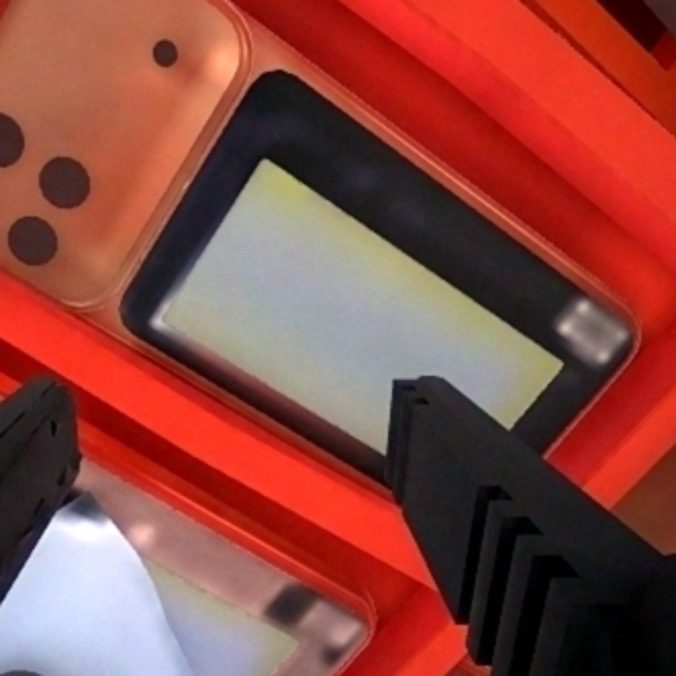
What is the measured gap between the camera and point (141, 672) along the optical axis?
0.392 ft

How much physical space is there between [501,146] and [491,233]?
0.023 m

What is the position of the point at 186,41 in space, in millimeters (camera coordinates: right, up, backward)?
(-33, 61, -85)

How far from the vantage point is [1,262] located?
0.085 m

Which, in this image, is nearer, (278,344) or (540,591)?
(540,591)

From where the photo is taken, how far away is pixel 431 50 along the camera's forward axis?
0.340 ft

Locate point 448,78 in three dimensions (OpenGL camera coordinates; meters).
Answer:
(0.022, 0.061, -0.112)

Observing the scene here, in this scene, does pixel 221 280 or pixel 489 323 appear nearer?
pixel 221 280

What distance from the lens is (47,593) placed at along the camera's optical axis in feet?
0.340

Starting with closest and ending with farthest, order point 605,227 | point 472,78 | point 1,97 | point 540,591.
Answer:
point 540,591 → point 1,97 → point 472,78 → point 605,227

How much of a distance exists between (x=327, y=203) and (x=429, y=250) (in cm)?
2.7

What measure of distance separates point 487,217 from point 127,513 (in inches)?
4.58

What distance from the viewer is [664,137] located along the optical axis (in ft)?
0.376

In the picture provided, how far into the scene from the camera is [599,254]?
0.442ft

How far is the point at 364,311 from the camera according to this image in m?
0.112

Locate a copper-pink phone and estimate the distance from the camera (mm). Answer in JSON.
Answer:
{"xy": [284, 644], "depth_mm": 132}

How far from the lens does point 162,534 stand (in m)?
0.115
